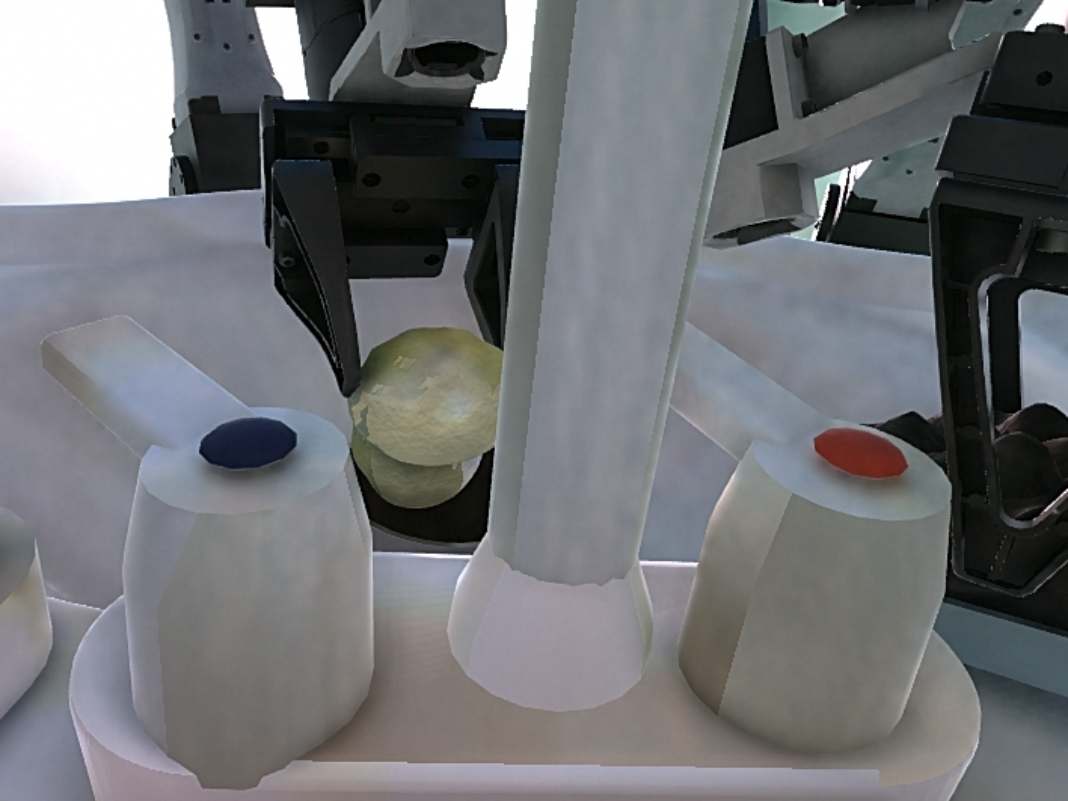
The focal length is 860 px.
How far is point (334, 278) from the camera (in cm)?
28.4
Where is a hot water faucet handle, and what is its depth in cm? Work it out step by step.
Location: (759, 626)
Opposite edges: (790, 749), (812, 408)
Span in the image = √((812 - 790)² + (749 - 408)²) = 342 px
Real span ≈ 5.9 cm
Distance = focal length · real span / span in the image = 860 · 5.9 / 342 = 14.8 cm
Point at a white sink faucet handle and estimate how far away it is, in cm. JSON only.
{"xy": [210, 589], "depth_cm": 12.3}
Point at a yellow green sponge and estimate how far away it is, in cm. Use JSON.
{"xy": [417, 411], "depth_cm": 27.7}
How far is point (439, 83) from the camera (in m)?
0.261
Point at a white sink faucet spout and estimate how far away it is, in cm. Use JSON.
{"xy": [632, 50], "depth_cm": 10.2}
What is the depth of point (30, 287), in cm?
37.4
